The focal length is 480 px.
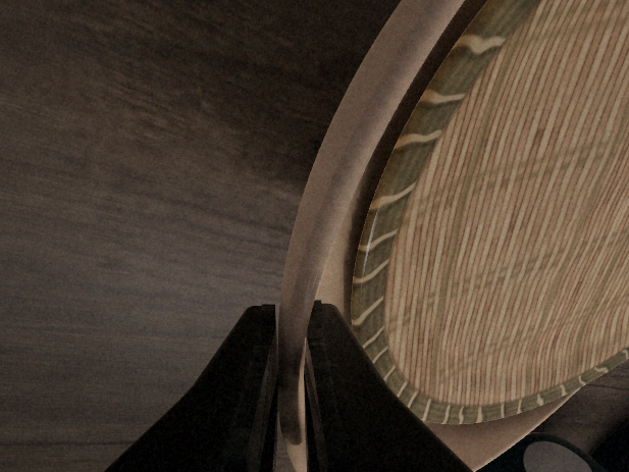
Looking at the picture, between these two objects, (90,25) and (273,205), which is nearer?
(90,25)

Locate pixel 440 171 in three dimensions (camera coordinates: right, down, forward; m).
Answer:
(0.026, -0.013, 0.100)

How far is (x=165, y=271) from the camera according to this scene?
7.64 inches

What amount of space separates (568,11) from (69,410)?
8.90 inches

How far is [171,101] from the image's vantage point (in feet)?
0.543

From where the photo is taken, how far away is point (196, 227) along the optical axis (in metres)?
0.190

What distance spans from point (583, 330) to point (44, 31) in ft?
0.687

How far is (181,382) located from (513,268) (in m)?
0.157

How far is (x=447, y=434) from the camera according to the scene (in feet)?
0.568

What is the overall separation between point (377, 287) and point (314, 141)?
0.098 metres

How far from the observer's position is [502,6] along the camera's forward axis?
79mm

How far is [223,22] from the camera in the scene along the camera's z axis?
0.160 m

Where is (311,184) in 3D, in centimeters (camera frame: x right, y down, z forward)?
(0.0, -0.8, 7.6)

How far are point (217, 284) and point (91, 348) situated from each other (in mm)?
57

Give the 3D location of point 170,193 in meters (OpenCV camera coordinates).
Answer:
(-0.054, -0.016, 0.180)

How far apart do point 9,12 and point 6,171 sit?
0.049 metres

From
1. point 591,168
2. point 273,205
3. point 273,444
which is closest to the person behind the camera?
point 273,444

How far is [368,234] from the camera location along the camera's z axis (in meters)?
0.098

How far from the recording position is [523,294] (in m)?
0.149

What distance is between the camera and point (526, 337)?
16.6 centimetres

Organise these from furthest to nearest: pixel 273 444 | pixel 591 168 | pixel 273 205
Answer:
pixel 273 205
pixel 591 168
pixel 273 444

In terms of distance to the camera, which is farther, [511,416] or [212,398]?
[511,416]

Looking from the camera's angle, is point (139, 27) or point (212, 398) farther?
point (139, 27)
